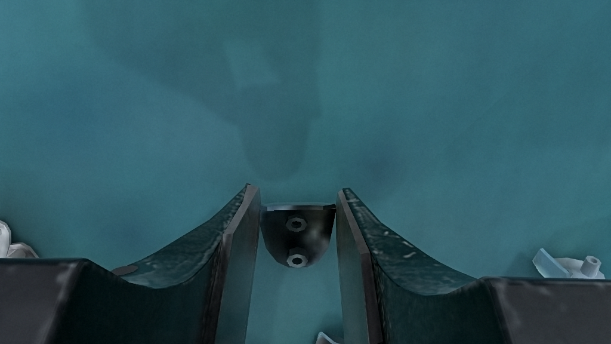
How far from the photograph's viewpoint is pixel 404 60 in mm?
163

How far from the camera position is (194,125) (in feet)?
0.547

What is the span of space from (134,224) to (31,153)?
5.0 centimetres

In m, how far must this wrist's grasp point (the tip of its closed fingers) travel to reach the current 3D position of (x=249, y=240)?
0.030

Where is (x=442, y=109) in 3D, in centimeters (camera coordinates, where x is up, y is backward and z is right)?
(2.6, -17.0, 5.7)

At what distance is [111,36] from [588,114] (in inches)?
7.76

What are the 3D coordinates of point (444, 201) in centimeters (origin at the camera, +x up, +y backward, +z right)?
(-1.3, -18.5, 6.3)

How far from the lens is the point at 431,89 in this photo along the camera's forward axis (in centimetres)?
16.7

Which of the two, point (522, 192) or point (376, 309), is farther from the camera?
point (522, 192)

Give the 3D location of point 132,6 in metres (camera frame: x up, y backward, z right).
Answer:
(0.061, -0.151, -0.064)

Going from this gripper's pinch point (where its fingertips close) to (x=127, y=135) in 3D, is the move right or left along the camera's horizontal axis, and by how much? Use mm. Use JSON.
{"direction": "left", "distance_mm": 70}

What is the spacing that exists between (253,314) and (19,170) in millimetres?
121

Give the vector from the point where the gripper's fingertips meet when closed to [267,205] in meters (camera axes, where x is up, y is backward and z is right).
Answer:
(-0.008, -0.005, -0.011)

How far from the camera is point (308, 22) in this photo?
15.6 centimetres

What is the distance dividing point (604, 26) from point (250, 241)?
0.530 ft

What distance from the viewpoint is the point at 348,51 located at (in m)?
0.160

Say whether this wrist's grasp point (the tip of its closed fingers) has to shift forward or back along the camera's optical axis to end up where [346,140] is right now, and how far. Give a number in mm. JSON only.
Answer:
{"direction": "forward", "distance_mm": 27}

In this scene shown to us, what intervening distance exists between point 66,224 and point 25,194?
0.020 metres

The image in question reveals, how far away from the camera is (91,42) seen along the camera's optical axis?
15.4cm

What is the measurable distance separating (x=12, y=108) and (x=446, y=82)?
0.174 metres

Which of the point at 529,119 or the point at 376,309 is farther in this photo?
the point at 529,119

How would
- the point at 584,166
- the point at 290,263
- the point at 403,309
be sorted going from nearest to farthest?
the point at 403,309
the point at 290,263
the point at 584,166

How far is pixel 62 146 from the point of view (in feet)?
0.547

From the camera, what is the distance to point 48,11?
15.0 centimetres

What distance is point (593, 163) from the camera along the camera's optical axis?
0.183m

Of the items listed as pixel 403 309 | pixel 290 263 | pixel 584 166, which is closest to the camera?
pixel 403 309

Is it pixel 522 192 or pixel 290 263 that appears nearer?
pixel 290 263
